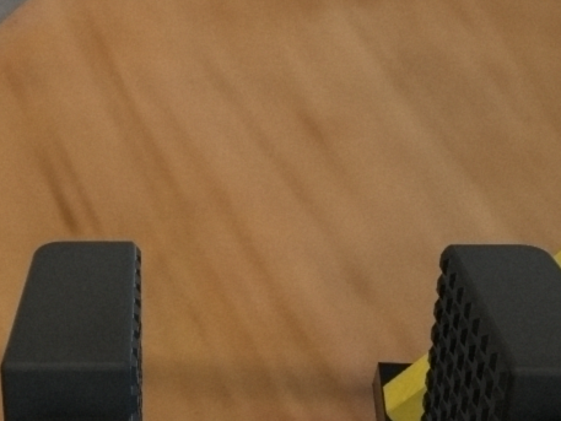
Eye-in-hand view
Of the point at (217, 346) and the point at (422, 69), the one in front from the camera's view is the point at (217, 346).
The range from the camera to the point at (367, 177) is 41.7 cm.
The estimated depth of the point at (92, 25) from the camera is 46.7 cm.
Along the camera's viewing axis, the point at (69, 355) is 6.5 cm out.
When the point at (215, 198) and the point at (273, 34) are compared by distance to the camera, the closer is the point at (215, 198).
